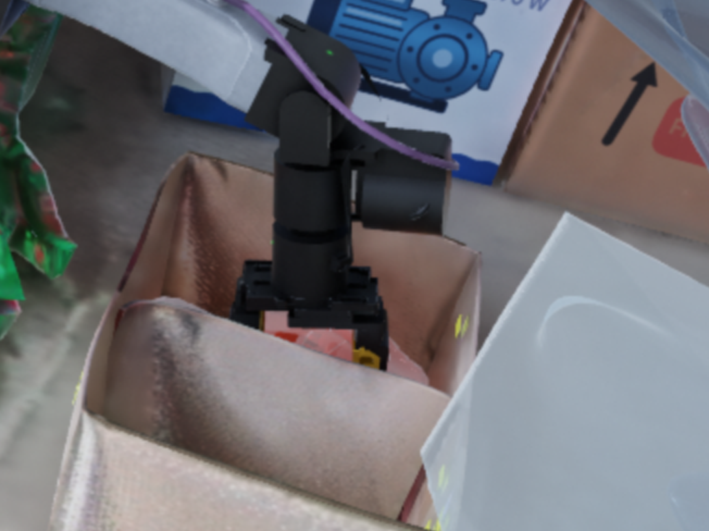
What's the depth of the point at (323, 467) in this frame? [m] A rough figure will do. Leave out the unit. 1.3
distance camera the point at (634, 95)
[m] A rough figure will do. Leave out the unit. 1.8
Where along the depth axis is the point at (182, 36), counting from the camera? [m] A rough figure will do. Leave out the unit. 1.2
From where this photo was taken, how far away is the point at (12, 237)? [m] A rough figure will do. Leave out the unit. 1.4
